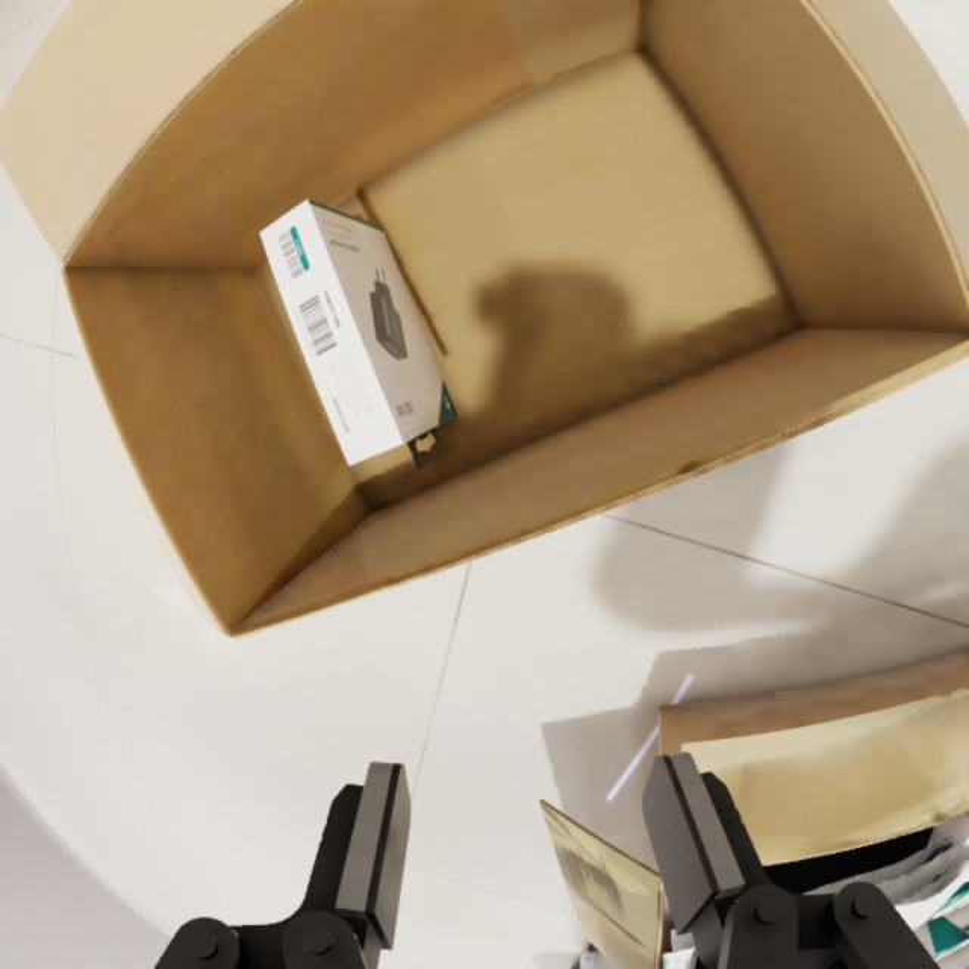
Question: Operator check: the charger box at pixel column 358, row 329 left or right of TCP?
[A] left [B] right
Answer: A

Question: From the jaws, how far left or right is pixel column 88, row 105?
[A] 20.6 centimetres right [B] 20.6 centimetres left
Answer: B

Question: Which way is pixel column 806, row 563 from the fingertips, left or right, and how far?
[A] 23.6 centimetres left [B] 23.6 centimetres right
Answer: B

Question: how far in front of the tool tip is the charger box at pixel column 358, row 329, along the approach
[A] 8.9 centimetres [B] 19.1 centimetres [C] 41.0 centimetres
Answer: B

Question: As viewed from the wrist camera, by how much is the charger box at pixel column 358, row 329 above or below the gripper's line?
[A] 9.4 centimetres up [B] 9.4 centimetres down
Answer: A

